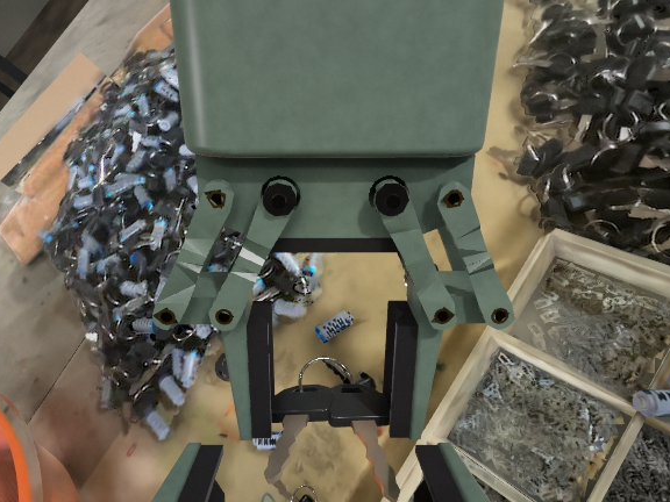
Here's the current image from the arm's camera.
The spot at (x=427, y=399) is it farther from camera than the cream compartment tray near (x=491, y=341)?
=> No
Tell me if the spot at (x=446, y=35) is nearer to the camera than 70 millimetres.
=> No
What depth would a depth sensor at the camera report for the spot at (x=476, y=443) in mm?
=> 312 millimetres
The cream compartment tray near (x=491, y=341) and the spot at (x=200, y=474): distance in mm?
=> 226 millimetres
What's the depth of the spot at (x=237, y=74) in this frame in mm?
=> 128 millimetres
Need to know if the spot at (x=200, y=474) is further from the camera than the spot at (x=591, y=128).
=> No
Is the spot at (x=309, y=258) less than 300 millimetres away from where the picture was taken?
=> No
